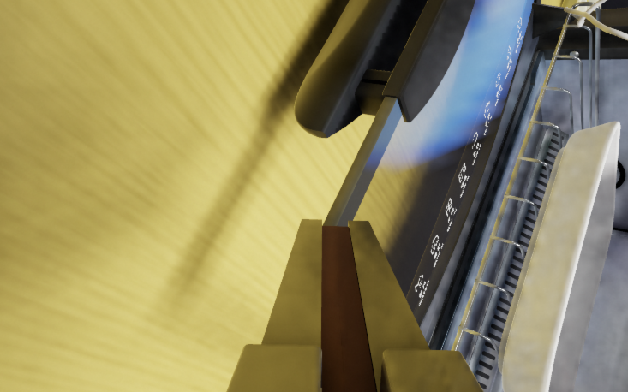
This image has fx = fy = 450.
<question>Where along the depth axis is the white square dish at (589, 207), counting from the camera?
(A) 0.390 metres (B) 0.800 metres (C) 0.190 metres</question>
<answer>(C)</answer>
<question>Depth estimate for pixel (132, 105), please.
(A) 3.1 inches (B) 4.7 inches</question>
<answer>(B)</answer>
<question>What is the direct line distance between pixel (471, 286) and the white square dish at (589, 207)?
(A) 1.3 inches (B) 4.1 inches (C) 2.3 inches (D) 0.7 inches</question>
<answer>(B)</answer>
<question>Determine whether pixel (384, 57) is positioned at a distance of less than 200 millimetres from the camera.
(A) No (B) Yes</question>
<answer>(B)</answer>
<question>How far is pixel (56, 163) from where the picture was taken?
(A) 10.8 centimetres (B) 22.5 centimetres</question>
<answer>(A)</answer>
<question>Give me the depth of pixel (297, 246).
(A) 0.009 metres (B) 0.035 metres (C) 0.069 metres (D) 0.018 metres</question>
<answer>(C)</answer>
